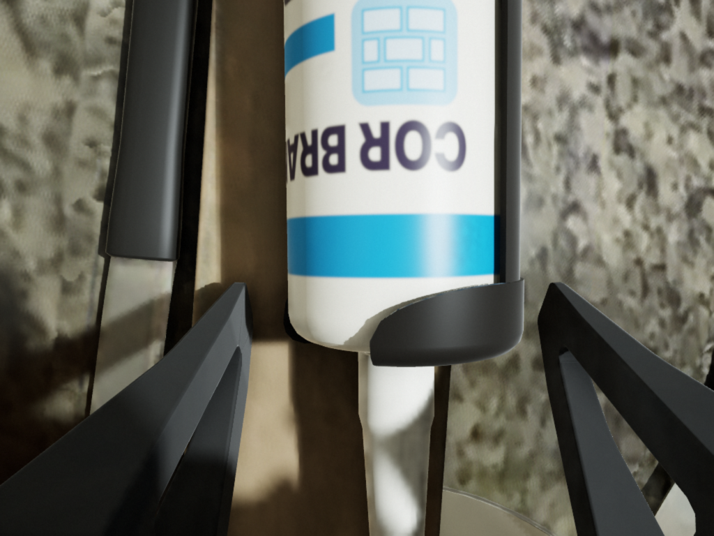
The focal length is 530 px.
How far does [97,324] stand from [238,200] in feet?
0.18

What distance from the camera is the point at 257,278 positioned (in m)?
0.14

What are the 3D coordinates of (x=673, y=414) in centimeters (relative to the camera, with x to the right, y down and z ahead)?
(4.7, 2.2, 7.9)

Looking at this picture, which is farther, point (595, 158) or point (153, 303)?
point (595, 158)

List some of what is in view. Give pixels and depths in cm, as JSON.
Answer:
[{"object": "black caulking gun", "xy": [483, 330], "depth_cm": 9.6}, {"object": "black handled knife", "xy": [153, 96], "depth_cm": 14.0}]

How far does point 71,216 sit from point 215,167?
46 mm

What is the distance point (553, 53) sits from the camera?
0.583 ft

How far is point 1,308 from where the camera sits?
0.469 ft

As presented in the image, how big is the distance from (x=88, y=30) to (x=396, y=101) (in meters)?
0.10

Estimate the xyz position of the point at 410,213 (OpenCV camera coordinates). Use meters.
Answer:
(0.009, -0.010, 0.094)

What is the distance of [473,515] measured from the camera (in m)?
0.27

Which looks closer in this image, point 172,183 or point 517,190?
point 517,190

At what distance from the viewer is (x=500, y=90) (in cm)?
10.3

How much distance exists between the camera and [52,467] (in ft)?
0.23

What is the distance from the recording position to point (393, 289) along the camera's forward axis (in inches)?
3.73

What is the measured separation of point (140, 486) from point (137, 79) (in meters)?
0.11

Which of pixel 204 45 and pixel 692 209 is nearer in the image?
pixel 204 45

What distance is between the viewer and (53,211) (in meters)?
0.14
